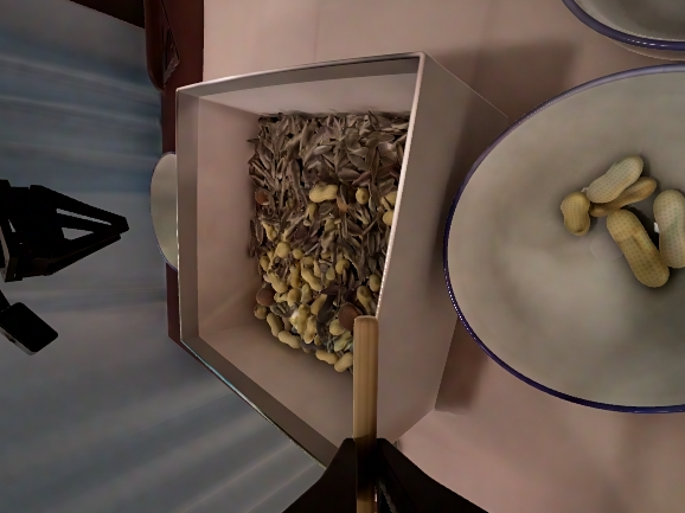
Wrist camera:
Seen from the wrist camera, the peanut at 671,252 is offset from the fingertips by 15.1cm to the right.
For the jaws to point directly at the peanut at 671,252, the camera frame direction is up.
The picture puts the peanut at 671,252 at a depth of 16.2cm.
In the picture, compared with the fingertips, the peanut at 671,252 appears higher.
